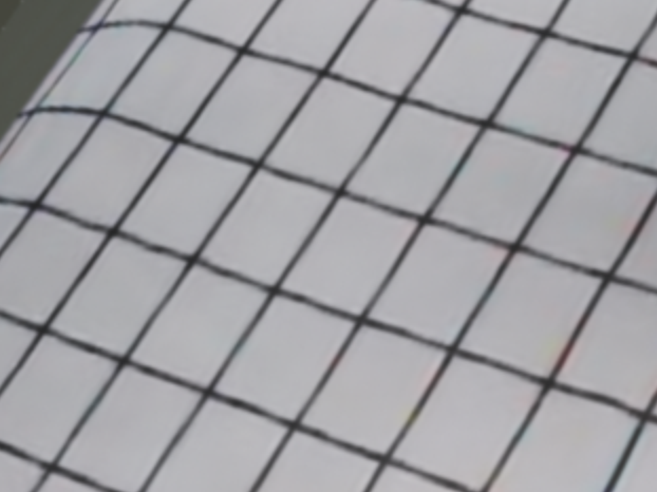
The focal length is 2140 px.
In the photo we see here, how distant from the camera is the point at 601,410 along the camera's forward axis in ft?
2.349

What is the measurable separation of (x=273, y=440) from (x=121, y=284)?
9.8 centimetres

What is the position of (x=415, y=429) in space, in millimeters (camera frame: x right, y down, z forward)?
(30, 63, 732)

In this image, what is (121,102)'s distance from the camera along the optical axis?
2.816 feet

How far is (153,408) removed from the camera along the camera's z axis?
0.768 metres

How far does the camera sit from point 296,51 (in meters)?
0.849

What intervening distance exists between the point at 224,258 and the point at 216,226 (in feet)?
0.052

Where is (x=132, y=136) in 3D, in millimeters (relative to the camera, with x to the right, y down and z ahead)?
(-76, -43, 846)

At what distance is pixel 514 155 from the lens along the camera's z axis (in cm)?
78.9

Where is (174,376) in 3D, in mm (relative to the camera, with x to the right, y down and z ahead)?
(-55, 47, 773)

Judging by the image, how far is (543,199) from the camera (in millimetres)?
774

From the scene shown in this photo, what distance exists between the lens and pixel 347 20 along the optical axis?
0.851 metres

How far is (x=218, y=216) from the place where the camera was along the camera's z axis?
811mm

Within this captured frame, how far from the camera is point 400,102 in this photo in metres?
0.819
